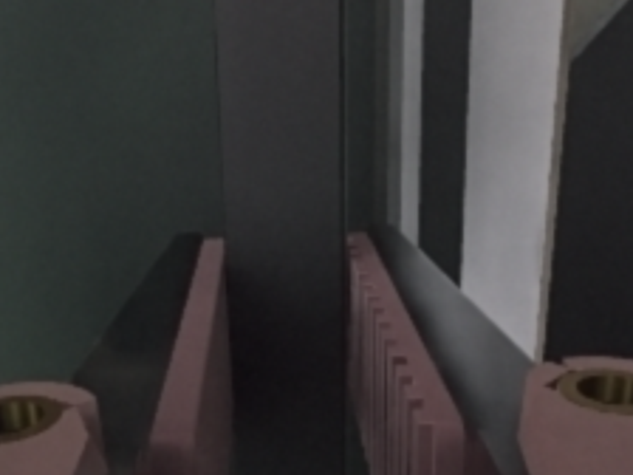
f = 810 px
<question>Straight-line distance, the spot at pixel [323, 343] to the spot at pixel [447, 117]? (Unit: centimetres)</question>
<answer>18.0 centimetres.</answer>
<question>closer to camera: the spot at pixel [323, 343] or the spot at pixel [625, 38]?</question>
<answer>The spot at pixel [323, 343].</answer>
<question>Say the depth of the spot at pixel [447, 117]. (Unit: centimetres)</question>
<answer>26.4 centimetres.</answer>
<question>What's the camera's distance to the spot at pixel [464, 275]? (Unit: centimetres)</question>
<answer>30.8 centimetres.</answer>
